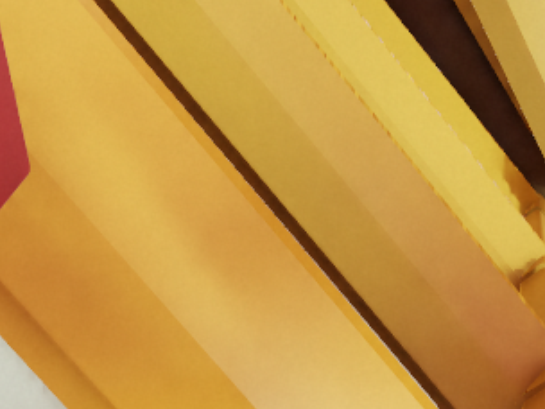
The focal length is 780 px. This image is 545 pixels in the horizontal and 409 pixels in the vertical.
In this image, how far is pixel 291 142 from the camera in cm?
28.1

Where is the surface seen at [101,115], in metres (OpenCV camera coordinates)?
(-0.031, -0.016, 0.150)

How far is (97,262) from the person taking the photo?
146 millimetres

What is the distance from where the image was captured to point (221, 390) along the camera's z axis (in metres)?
0.144

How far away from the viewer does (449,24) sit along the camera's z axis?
59.3 cm

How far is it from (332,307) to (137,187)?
0.043 metres

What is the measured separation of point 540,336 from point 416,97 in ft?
0.575

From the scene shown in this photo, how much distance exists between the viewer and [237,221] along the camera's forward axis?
15.2 cm

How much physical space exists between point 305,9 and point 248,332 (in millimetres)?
297

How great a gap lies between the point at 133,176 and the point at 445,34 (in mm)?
489

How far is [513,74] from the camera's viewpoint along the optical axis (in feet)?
1.651

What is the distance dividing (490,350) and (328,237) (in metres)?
0.072

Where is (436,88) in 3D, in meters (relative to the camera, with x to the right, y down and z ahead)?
(0.116, -0.081, 0.553)

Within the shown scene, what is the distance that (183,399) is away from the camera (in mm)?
147

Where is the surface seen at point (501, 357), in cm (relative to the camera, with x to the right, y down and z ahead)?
(8.4, 5.6, 27.6)

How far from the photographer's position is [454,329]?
0.277m

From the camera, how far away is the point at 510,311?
28.2 centimetres

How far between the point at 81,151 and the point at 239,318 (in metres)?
0.042
